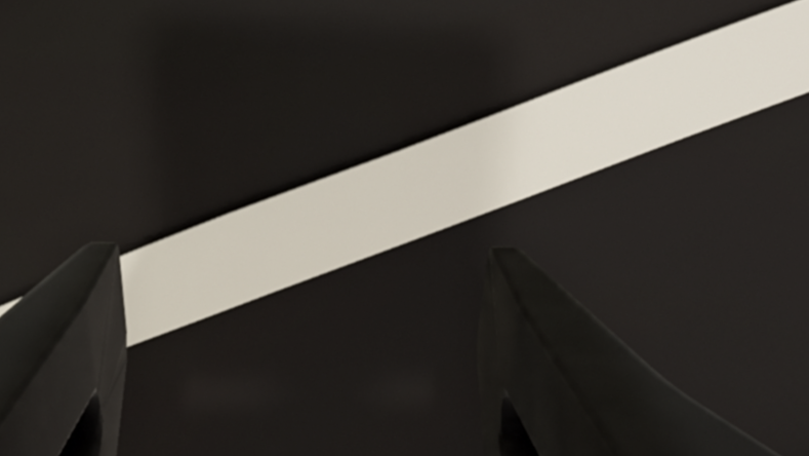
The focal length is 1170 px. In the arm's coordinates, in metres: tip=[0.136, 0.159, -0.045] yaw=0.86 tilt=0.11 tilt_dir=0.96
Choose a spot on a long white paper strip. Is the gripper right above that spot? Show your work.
Long white paper strip: at (408, 181)
Spot straight below the gripper: (277, 113)
Offset right in the picture ≈ 0.017 m
Offset up in the picture ≈ -0.010 m
Picture right, in the arm's axes = (cos(yaw), sin(yaw)) = (cos(0.86), sin(0.86)) = (0.652, 0.758)
Picture up, in the arm's axes = (-sin(yaw), cos(yaw)) = (-0.758, 0.652)
Move = offset right * picture right + offset up * picture up = 0.017 * (0.652, 0.758) + (-0.010) * (-0.758, 0.652) = (0.019, 0.006) m
New position = tip + move = (0.136, 0.159) + (0.019, 0.006) = (0.155, 0.165) m
Length of the move = sqrt(0.019^2 + 0.006^2) = 0.01992 m
Lined up (within 0.02 m)? 0.01992 < 0.02, so yes
